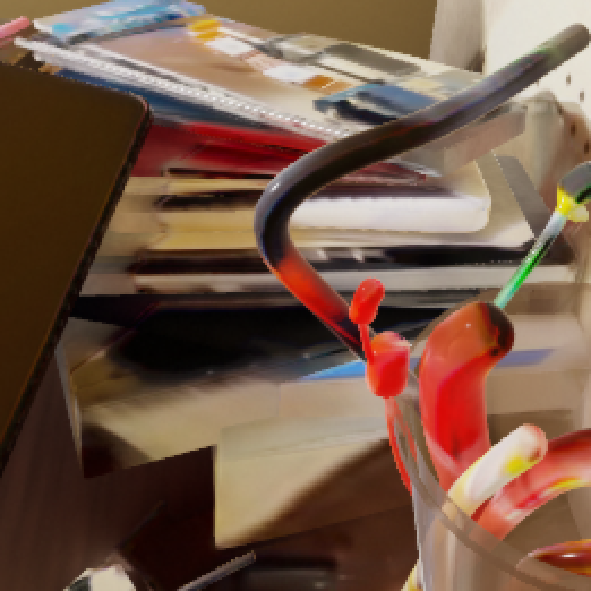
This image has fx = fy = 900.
- the surface at (186, 395) vs the dark curved rod seen at (515, 78) farther: the surface at (186, 395)
- the surface at (23, 329) camera distance: 260 millimetres
- shallower of the surface at (395, 438) and the surface at (180, 377): the surface at (395, 438)
- the surface at (363, 234) camera distance: 291 millimetres
- the surface at (542, 55) z distance from camera: 161 millimetres
- the surface at (252, 336) depth (from camera): 282 millimetres
- 3D dist the surface at (252, 336) to the dark curved rod seen at (515, 78): 142 millimetres
